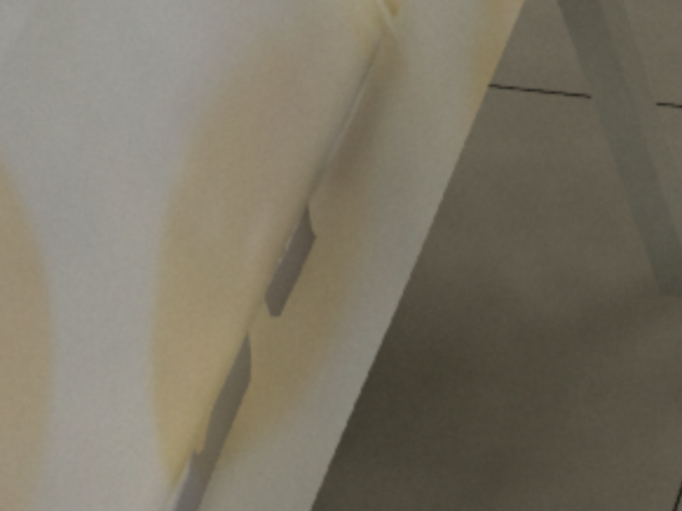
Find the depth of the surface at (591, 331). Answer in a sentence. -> The surface at (591, 331) sits about 1.94 m away.
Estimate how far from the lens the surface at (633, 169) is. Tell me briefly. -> 1.79 m from the camera.
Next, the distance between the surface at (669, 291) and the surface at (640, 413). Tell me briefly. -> Roughly 0.12 m.
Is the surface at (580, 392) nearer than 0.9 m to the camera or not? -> No
